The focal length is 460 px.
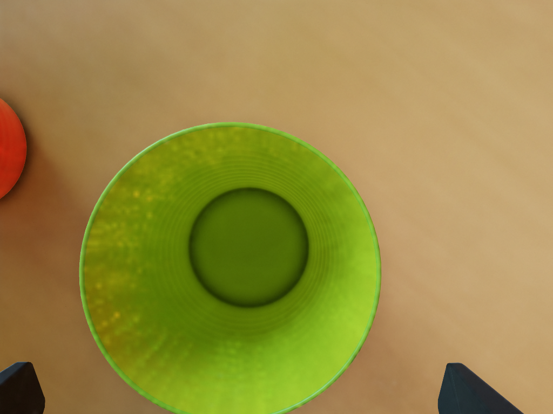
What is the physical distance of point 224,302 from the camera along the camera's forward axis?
0.634ft

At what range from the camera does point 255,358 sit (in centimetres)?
14.5

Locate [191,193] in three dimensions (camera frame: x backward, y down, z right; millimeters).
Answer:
(-166, -5, -31)

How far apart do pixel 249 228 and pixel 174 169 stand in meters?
0.066

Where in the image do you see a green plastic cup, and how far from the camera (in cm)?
(285, 237), 19.4 cm

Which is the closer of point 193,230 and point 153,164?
point 153,164

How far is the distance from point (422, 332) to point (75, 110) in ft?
0.584

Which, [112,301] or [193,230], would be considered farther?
[193,230]

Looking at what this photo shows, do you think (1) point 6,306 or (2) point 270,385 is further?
(1) point 6,306

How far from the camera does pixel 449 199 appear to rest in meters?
0.197

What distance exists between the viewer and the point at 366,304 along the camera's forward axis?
119mm

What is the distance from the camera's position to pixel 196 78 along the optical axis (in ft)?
0.648

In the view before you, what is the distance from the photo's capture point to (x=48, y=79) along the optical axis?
0.197m

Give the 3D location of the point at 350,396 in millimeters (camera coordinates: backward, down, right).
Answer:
(-197, 82, 32)

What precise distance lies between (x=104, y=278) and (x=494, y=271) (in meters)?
0.159

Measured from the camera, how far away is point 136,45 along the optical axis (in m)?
0.198

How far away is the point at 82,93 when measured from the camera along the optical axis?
19.7 cm

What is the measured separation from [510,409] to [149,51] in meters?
0.184
